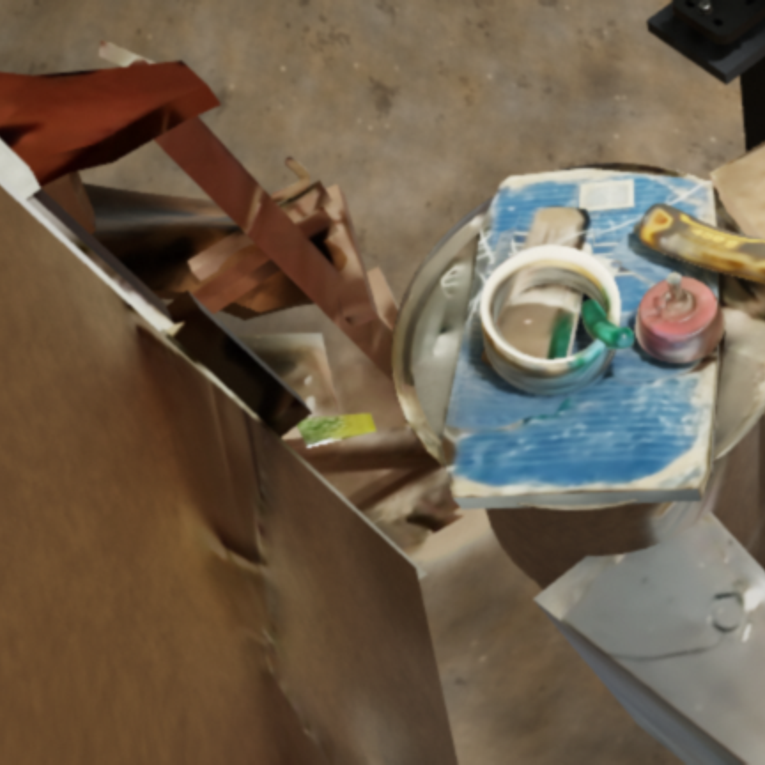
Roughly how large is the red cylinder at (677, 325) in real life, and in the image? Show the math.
Actual size: about 6.3 cm
Opposite edges: (660, 360), (700, 281)
Apparent size = sqrt((700 - 660)^2 + (360 - 281)^2) = 89 px
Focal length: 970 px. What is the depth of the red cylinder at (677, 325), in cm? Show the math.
Depth = focal length * actual size / apparent size = 970 * 6.3 / 89 = 68.7 cm
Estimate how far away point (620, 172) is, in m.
0.791
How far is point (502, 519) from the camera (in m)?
0.834
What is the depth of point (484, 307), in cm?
68.8
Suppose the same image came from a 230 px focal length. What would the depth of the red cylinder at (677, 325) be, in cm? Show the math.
Depth = focal length * actual size / apparent size = 230 * 6.3 / 89 = 16.3 cm
